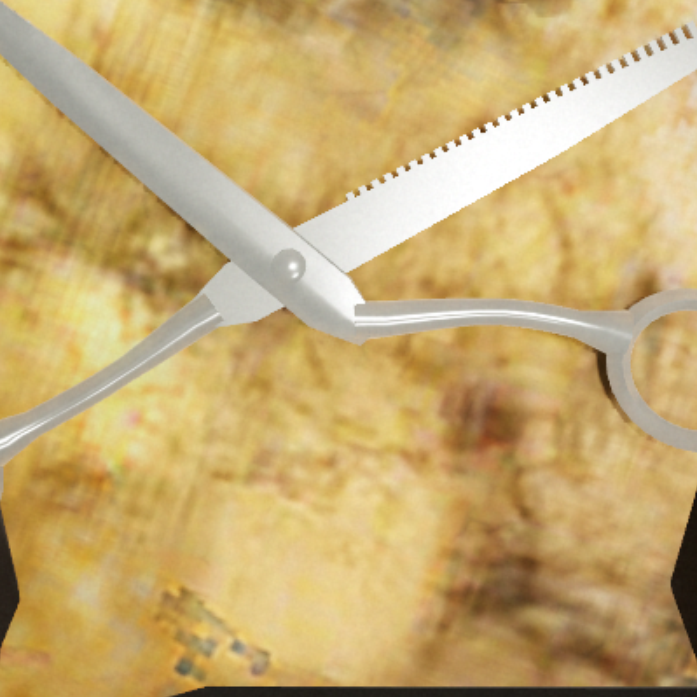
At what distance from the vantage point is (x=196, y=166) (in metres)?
0.160

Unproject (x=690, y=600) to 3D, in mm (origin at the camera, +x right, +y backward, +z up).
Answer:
(34, -117, -25)

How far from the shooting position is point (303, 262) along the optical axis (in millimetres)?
160

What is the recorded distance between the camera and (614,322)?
16.2cm

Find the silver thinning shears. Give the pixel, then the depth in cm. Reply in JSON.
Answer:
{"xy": [327, 303], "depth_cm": 16.1}

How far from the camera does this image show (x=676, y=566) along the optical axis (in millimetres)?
121

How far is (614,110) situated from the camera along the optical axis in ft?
0.539

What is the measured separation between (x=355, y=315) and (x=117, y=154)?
0.133 feet

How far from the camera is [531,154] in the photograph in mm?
164

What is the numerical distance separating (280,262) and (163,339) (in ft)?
0.065

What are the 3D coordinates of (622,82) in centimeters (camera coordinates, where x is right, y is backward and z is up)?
(3.9, -16.4, 3.8)

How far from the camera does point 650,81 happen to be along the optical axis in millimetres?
164

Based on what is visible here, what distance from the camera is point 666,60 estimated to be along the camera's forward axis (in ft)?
0.540

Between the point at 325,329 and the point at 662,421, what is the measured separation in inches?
1.94
